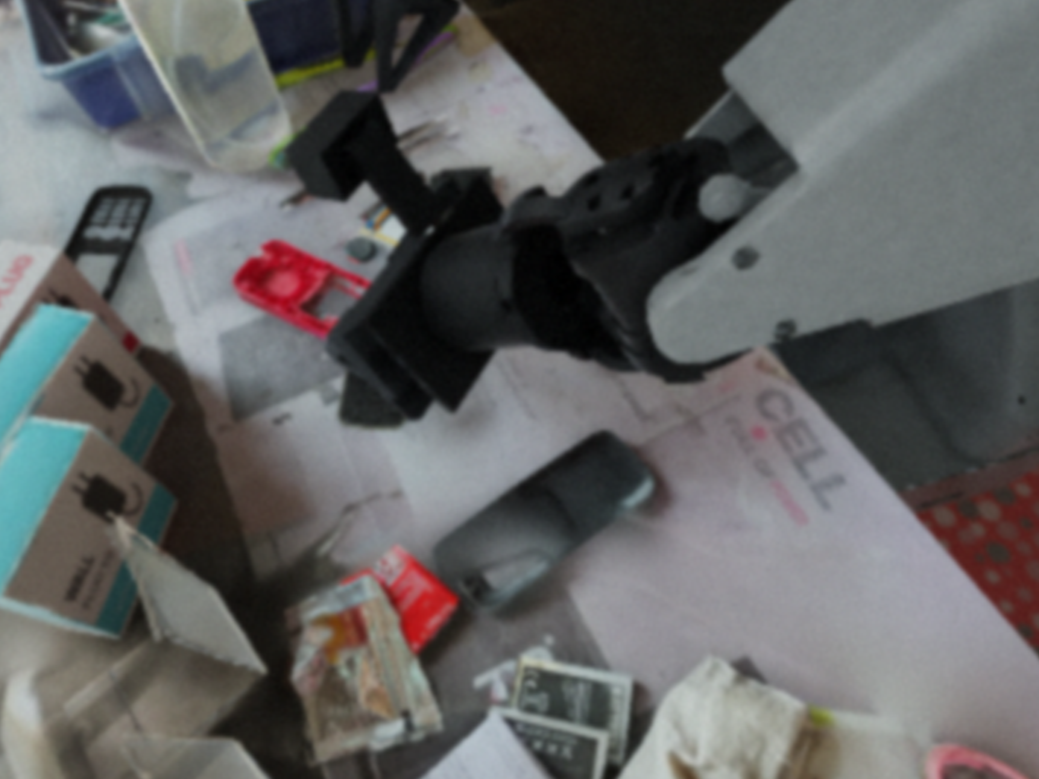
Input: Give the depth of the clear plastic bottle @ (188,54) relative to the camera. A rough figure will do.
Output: 43 cm from the camera.
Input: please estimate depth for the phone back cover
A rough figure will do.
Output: That's 34 cm.
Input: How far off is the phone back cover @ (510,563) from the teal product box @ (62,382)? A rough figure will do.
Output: About 23 cm apart.
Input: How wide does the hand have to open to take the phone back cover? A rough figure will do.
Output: Close to 5 cm.
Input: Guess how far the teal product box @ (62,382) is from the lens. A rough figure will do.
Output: About 32 cm.
